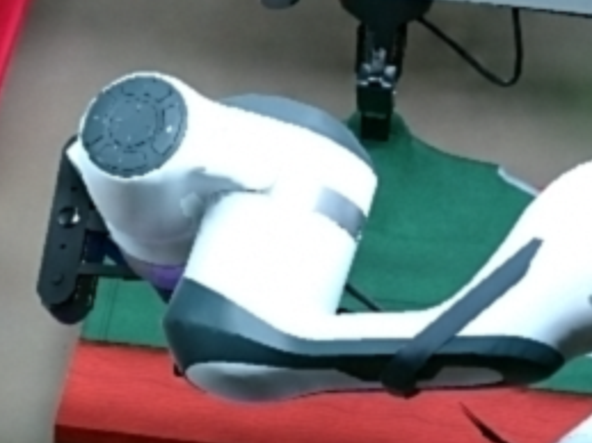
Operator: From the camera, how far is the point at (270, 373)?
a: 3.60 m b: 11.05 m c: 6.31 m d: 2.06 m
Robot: a
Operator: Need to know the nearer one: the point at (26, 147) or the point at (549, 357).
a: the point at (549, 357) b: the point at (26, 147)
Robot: a
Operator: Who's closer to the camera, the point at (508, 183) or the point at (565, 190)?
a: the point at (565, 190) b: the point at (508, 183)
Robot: a
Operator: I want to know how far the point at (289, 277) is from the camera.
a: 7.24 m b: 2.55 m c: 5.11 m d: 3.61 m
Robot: d
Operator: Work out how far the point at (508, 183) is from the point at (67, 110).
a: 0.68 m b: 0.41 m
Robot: b
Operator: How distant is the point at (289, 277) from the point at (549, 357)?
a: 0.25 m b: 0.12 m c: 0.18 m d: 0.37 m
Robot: c
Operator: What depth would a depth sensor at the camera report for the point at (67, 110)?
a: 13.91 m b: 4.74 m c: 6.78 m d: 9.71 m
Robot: b
